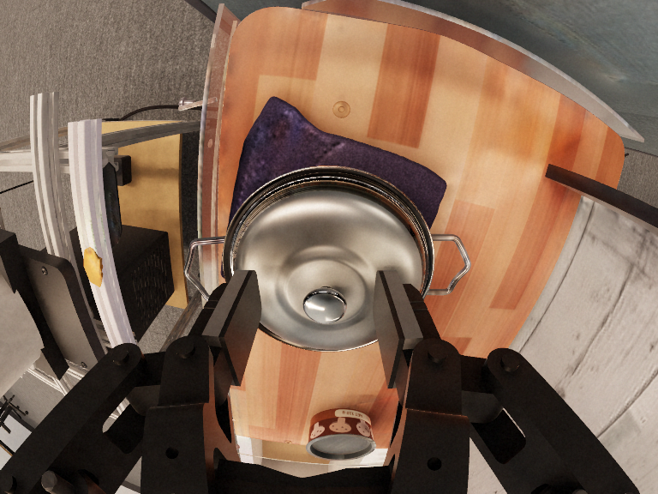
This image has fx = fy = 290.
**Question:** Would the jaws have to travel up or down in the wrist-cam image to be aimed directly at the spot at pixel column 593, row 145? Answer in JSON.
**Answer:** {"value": "up"}

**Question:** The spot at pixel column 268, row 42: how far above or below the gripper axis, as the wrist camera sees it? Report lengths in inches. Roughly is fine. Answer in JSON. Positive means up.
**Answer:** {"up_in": 4}

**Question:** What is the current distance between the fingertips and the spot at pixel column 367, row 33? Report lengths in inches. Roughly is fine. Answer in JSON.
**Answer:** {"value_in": 5}

